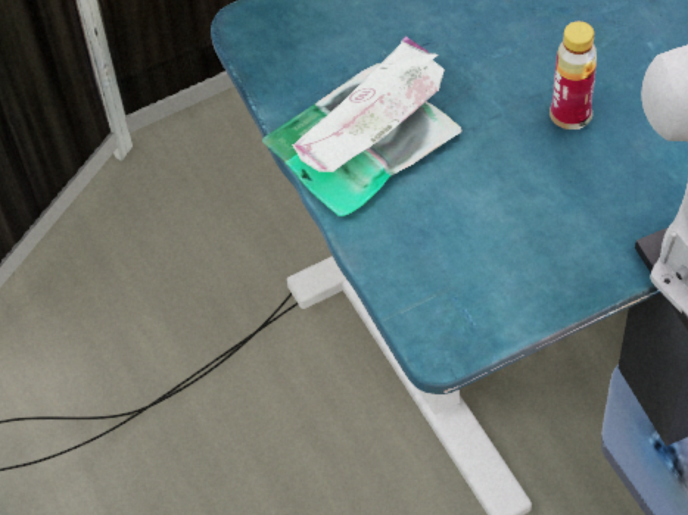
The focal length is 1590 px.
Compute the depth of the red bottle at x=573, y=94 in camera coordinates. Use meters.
2.06 m
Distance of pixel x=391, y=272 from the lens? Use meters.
2.02 m
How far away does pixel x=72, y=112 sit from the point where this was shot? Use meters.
2.85 m
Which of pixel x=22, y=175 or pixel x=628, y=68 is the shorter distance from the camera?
pixel x=628, y=68
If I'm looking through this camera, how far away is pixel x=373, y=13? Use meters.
2.26 m
